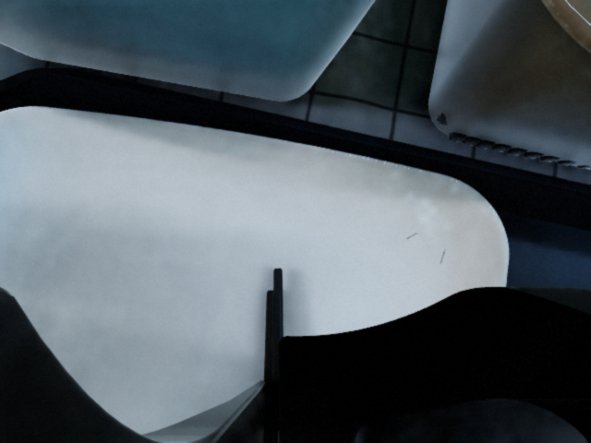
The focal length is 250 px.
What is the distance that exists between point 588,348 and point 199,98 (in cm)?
13.6

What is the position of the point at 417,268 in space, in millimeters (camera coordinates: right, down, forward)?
(58, 22, 118)

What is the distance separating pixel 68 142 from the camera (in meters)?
0.108

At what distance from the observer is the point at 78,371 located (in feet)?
0.364

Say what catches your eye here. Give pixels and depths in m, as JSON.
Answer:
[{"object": "black chopsticks", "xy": [269, 309], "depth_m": 0.108}]

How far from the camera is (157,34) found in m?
0.087

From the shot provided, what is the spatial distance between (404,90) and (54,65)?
0.626 feet

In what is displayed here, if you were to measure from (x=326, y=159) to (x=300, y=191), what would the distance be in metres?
0.020

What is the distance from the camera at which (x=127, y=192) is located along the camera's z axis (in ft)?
0.384

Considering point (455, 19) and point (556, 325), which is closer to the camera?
point (556, 325)

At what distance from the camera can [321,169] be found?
0.114 metres

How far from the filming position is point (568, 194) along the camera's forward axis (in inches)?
4.77

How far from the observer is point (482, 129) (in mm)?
115

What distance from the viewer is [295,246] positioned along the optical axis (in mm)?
120

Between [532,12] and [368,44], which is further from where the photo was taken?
[368,44]

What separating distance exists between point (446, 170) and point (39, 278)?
0.645 ft

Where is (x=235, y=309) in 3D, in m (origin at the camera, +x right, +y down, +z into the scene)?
(-0.028, 0.041, 0.115)

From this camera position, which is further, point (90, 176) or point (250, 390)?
point (90, 176)
